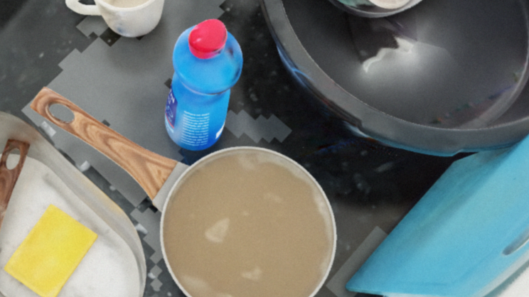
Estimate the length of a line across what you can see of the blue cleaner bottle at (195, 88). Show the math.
Actual size ≈ 5.9 cm
Edges: (171, 83), (229, 95)
Size in the image = sqrt((229 - 171)^2 + (95 - 83)^2) = 59 px
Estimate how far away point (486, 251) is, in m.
0.563
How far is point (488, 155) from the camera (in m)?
0.750
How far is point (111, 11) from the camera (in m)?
0.820
